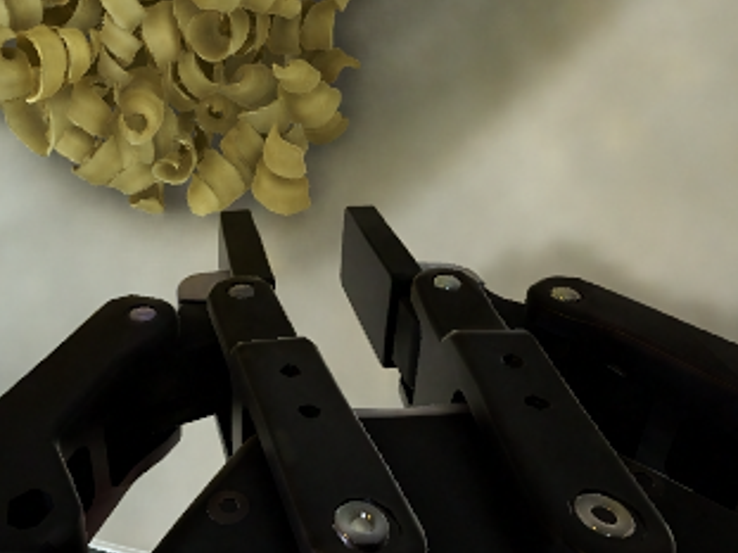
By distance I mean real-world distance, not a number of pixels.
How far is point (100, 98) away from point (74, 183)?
1.28 inches

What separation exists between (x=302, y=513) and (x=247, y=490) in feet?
0.042

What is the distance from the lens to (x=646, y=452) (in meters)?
0.128

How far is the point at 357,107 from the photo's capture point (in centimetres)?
26.2

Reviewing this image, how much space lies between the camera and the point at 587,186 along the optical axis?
0.705ft

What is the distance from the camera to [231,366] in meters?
0.106

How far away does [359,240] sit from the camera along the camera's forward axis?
158 millimetres

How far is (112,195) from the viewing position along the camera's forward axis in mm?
235

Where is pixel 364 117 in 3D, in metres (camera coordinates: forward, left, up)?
(0.261, 0.005, 0.058)

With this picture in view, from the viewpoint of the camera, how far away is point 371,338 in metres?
0.155

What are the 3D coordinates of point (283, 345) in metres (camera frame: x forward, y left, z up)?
(0.102, 0.013, -0.010)

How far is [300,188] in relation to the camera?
23.8cm

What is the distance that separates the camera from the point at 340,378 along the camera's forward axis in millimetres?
222

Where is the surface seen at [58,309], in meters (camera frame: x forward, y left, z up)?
(0.212, 0.102, -0.011)
